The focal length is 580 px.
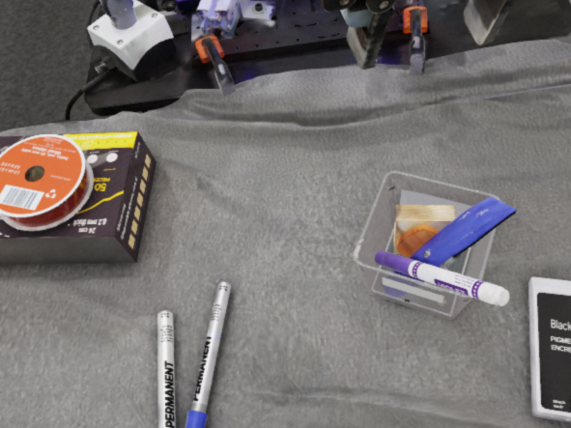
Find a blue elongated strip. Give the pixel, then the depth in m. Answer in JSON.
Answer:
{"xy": [472, 218], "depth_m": 0.486}

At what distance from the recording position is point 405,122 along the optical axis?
642 mm

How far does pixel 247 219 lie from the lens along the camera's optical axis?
0.600 m

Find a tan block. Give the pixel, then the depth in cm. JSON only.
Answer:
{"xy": [406, 241], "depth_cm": 52.5}

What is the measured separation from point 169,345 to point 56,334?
0.123 metres

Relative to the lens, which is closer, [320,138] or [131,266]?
[131,266]

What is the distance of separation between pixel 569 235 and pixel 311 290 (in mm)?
247

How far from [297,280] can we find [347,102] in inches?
8.55

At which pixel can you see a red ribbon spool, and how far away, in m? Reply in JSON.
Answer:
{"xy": [22, 176], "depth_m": 0.554}

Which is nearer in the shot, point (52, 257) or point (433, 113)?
point (52, 257)

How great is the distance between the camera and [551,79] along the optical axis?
0.650m

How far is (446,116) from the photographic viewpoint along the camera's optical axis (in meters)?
0.643

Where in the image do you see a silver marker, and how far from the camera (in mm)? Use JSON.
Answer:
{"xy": [165, 395], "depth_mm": 495}

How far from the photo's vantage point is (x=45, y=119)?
5.731ft

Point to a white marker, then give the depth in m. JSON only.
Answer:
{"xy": [452, 281], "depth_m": 0.452}

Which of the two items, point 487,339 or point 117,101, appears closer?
point 487,339

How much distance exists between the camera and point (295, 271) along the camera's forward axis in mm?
562

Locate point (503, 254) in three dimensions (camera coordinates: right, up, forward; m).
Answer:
(0.204, -0.038, 0.547)

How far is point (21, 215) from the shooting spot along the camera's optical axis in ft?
1.733

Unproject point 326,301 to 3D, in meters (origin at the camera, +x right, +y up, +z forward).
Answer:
(0.038, -0.083, 0.542)

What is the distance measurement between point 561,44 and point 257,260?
0.434m

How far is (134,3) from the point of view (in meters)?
0.731
